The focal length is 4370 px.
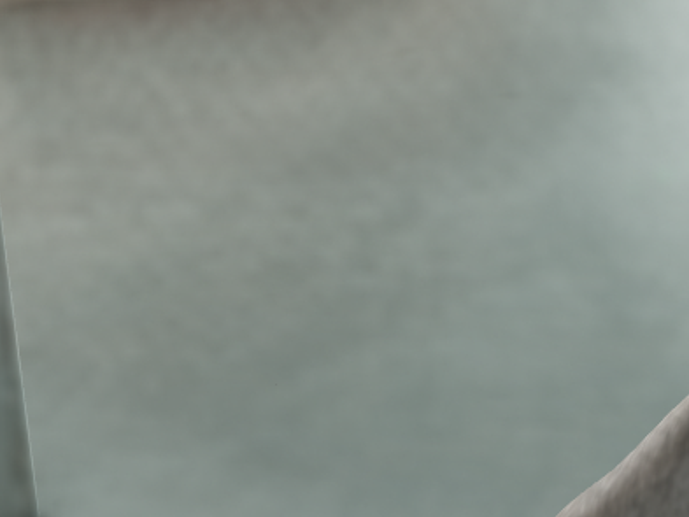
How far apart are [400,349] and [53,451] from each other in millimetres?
81

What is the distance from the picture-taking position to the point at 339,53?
994 mm

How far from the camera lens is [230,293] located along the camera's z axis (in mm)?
852

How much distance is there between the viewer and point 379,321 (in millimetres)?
839

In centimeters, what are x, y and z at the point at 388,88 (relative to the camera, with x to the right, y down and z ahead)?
(1.0, -3.8, 97.1)

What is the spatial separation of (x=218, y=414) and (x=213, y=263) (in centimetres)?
7.7

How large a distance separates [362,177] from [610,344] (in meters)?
0.103

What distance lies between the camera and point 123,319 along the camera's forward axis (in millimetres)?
838

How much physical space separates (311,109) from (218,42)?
0.051 meters

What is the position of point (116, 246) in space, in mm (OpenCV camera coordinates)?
(-46, -2, 875)

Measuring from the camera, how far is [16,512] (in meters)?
0.741

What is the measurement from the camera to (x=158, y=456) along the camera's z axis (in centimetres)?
77.7

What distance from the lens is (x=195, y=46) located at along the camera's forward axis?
997mm

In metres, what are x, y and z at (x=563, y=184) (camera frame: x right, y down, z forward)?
(0.046, -0.015, 0.913)

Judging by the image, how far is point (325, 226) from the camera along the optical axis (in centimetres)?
88.8

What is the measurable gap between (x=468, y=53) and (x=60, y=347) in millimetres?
200

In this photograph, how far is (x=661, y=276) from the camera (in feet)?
2.836
